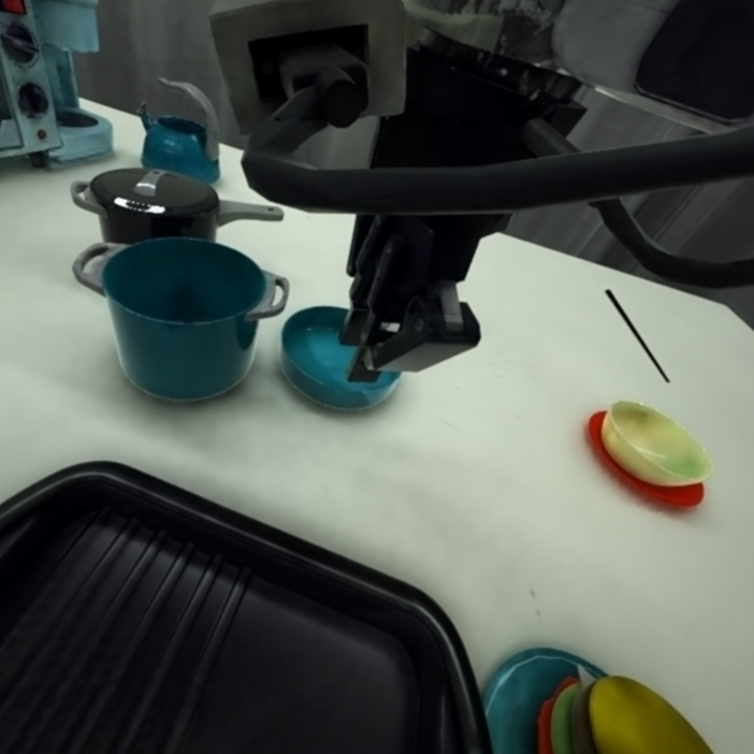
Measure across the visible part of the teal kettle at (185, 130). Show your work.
Actual span: about 11.6 cm
Opposite edges: (146, 132), (220, 130)
Span in pixels = sqrt((220 - 146)^2 + (132 - 130)^2) = 74 px
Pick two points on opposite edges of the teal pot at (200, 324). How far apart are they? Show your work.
Actual span: about 12.6 cm
Opposite edges: (126, 375), (205, 240)
Span in pixels = sqrt((205 - 126)^2 + (375 - 240)^2) = 156 px
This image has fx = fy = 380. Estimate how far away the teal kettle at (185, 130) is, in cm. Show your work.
Distance = focal length * actual span / span in pixels = 380 * 11.6 / 74 = 59.6 cm
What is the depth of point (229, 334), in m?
0.257
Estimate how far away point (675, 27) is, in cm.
9.3
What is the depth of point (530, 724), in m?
0.188
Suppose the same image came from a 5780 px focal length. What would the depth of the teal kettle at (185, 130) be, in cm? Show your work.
Distance = focal length * actual span / span in pixels = 5780 * 11.6 / 74 = 906.1 cm
